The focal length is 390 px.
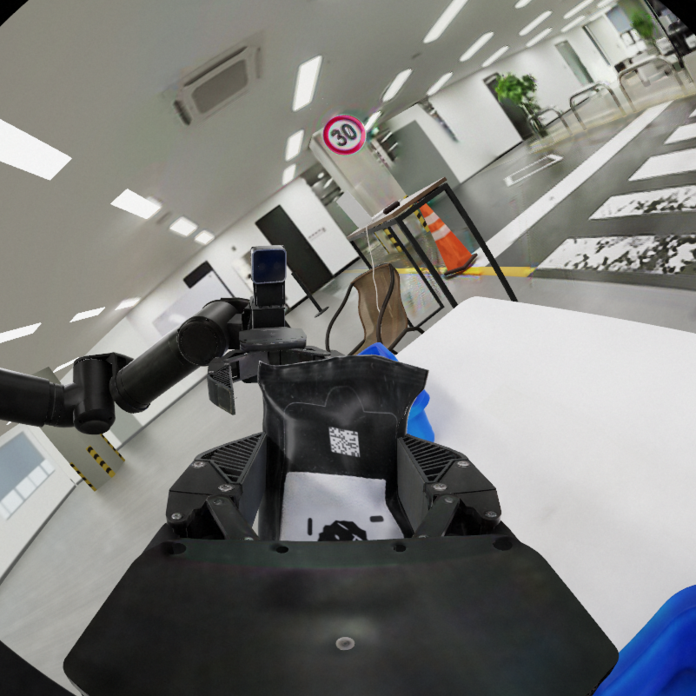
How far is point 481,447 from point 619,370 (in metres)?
0.191

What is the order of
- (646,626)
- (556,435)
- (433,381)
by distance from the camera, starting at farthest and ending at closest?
(433,381) > (556,435) > (646,626)

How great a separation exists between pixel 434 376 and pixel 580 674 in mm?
646

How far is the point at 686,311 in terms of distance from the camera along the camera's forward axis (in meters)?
1.206

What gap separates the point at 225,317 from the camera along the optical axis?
550 mm

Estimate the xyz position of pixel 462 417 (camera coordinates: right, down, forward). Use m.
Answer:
(0.160, 0.096, 0.517)

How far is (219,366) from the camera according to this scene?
0.382 m

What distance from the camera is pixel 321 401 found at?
182mm

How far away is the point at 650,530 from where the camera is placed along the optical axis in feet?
0.701

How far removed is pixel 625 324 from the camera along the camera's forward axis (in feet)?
1.385

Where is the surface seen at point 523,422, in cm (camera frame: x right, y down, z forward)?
(21.0, 9.0, 42.5)

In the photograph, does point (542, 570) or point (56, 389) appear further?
point (56, 389)

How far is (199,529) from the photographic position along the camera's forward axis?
0.106 meters

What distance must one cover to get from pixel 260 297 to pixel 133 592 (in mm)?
445

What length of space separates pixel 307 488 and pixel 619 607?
24.6cm

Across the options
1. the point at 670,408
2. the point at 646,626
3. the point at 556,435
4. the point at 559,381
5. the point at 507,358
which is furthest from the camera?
the point at 507,358

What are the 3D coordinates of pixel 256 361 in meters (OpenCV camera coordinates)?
(-0.102, 0.015, 0.426)

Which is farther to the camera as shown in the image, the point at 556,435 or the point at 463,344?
the point at 463,344

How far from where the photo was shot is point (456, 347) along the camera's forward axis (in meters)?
0.706

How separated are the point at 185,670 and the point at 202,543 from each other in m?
0.033

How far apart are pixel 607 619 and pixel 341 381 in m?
0.257

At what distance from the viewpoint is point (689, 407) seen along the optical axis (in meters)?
0.265

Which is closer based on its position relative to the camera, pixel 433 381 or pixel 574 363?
pixel 574 363
